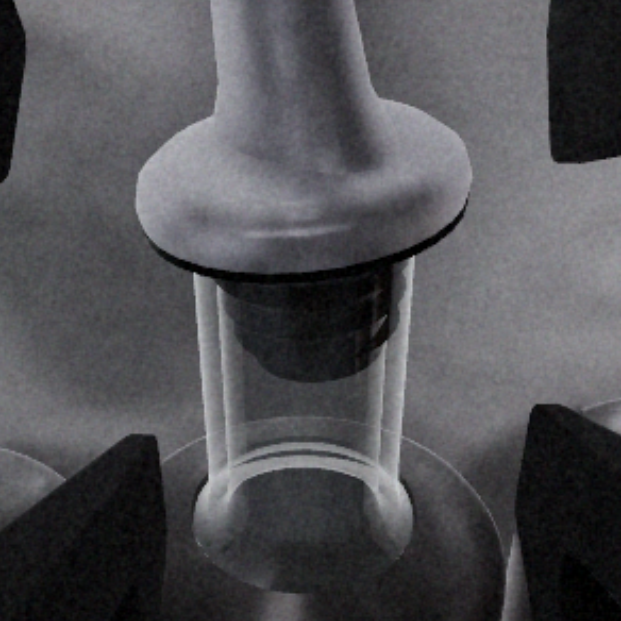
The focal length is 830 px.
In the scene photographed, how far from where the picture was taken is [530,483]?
0.081 metres

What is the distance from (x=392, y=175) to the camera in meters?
0.073

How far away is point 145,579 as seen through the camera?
76mm

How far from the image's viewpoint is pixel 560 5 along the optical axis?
68mm

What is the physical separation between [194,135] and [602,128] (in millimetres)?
43

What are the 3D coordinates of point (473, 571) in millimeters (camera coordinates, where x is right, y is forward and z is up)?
(20, 101, -32)

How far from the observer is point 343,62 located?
72 mm

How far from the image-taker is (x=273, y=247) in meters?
0.070

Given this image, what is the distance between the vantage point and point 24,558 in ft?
0.171

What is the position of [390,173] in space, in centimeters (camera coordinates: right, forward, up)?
(0.7, 7.3, 1.2)

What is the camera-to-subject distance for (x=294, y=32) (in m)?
0.070

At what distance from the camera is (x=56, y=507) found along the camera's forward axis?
0.199ft

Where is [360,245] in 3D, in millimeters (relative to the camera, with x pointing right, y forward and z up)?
(4, 71, 5)
